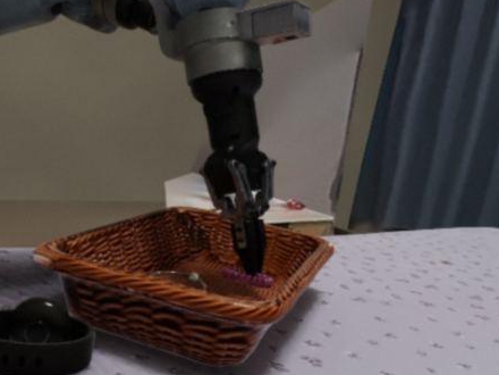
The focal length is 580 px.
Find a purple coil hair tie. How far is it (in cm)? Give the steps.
Pixel: (228, 272)
Edges: (221, 272), (273, 283)
Span in pixels = √((273 - 221)² + (283 - 272)²) = 53 px
Real span ≈ 5.1 cm
Depth = focal length · real span / span in pixels = 580 · 5.1 / 53 = 55.8 cm
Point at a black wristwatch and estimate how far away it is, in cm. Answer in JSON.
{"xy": [39, 340], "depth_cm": 39.7}
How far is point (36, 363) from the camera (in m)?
0.353
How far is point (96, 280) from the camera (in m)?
0.410
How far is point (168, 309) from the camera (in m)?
0.411
